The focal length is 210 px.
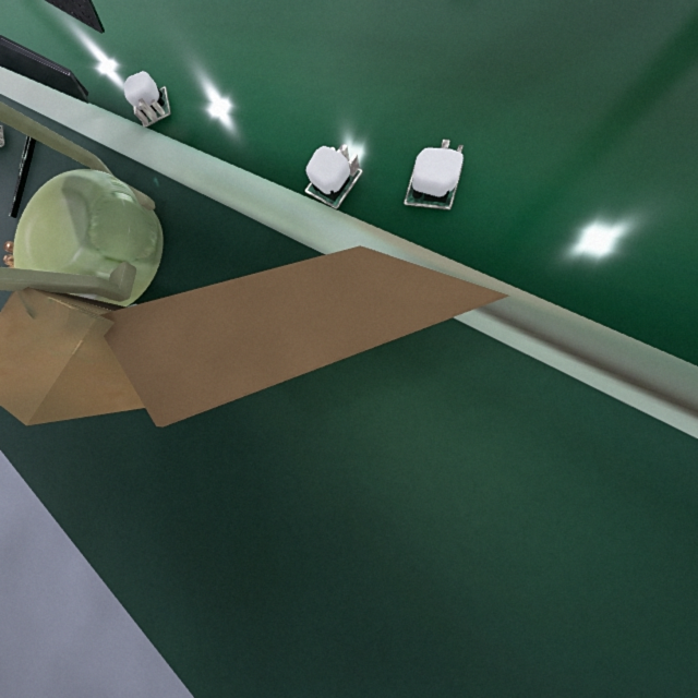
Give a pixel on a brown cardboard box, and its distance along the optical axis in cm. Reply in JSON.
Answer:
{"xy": [181, 371], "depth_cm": 12.3}

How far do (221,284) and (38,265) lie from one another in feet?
0.756

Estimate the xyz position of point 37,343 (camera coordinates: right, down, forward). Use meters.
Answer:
(-0.208, -0.004, 0.138)

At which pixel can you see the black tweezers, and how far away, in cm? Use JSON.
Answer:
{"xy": [24, 163], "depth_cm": 28.3}

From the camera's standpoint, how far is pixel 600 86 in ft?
0.524

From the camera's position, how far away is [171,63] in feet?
0.838

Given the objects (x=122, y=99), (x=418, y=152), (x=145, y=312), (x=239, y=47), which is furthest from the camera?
(x=122, y=99)

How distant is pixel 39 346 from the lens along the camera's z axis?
0.137 metres

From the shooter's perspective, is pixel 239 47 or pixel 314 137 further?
pixel 239 47

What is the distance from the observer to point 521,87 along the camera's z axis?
0.561 ft

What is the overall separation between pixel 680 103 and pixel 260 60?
0.375 meters

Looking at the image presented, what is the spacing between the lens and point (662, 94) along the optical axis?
0.496 feet

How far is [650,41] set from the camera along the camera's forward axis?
6.16 inches

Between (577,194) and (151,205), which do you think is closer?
(577,194)

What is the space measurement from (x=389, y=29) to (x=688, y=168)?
27.7 cm

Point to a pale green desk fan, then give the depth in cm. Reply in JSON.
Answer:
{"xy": [80, 256], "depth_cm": 18.9}

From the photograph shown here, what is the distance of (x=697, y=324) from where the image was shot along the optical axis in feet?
0.439

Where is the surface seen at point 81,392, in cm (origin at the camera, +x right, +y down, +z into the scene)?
(-19.1, 3.1, 14.7)

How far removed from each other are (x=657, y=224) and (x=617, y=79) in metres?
0.121

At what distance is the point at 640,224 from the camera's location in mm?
145
